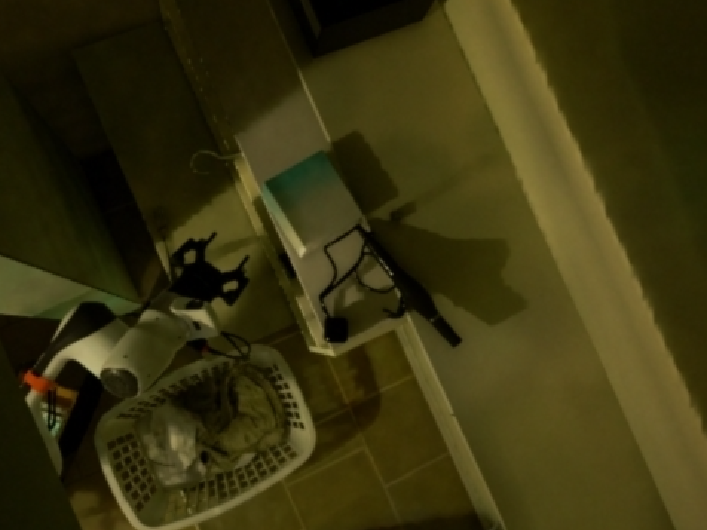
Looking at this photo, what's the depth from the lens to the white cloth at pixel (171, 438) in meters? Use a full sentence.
The white cloth at pixel (171, 438) has a depth from the camera of 2.25 m.

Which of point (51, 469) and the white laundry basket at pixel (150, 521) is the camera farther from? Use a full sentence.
Of the pair point (51, 469) and the white laundry basket at pixel (150, 521), the one farther out is the white laundry basket at pixel (150, 521).

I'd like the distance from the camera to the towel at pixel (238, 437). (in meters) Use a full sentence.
The towel at pixel (238, 437) is at a depth of 2.26 m.

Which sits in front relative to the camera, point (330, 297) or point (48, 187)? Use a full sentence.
In this photo, of point (330, 297) and point (48, 187), the one closer to the camera is point (330, 297).

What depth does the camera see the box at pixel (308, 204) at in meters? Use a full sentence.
The estimated depth of the box at pixel (308, 204) from the camera is 1.14 m.

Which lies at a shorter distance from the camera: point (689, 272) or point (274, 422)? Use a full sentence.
In the comparison between point (689, 272) and point (274, 422), the closer to the camera is point (689, 272).

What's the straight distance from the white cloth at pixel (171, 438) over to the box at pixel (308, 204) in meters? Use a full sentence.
The actual distance between the white cloth at pixel (171, 438) and the box at pixel (308, 204) is close to 1.39 m.

